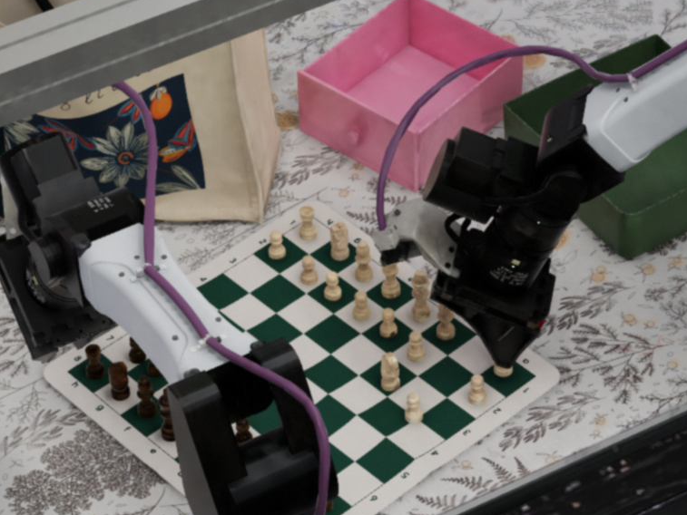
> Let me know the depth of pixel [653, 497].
around 8.0 feet
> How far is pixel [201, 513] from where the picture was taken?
around 6.5 feet
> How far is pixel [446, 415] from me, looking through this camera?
around 8.2 feet
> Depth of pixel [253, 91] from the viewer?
around 8.9 feet
